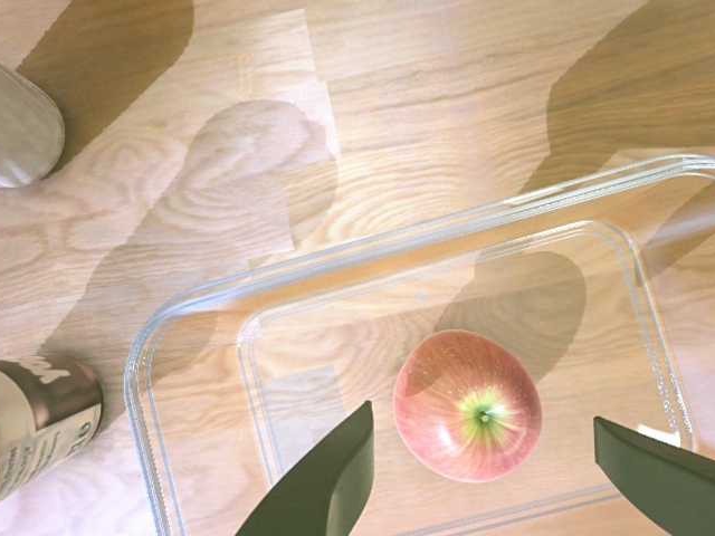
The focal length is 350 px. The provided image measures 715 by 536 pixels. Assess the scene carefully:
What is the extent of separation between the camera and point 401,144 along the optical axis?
0.713 feet

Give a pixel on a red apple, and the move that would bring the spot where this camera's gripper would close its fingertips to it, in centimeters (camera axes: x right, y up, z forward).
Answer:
(457,405), offset (-0.8, 0.9, 1.0)

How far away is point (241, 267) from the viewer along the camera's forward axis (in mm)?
226

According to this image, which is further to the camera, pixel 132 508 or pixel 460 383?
pixel 132 508

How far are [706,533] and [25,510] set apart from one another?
345 mm

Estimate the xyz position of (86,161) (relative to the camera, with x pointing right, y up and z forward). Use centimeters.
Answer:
(-17.5, 6.9, 24.1)

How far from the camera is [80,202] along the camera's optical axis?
241 mm

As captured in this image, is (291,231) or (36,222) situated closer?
(291,231)

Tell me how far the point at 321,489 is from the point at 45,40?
0.33 metres

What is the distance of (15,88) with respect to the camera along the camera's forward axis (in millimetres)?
209

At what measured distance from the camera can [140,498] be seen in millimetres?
228

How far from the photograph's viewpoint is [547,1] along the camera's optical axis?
0.689 feet

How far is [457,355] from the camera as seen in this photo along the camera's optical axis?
155 millimetres

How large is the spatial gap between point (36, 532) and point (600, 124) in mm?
431

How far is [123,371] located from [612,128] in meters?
0.34

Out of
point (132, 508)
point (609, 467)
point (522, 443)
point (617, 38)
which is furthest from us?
point (132, 508)

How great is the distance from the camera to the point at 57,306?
0.787 ft

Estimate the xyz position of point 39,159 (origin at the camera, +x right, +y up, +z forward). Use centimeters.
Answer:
(-19.2, 6.6, 22.8)
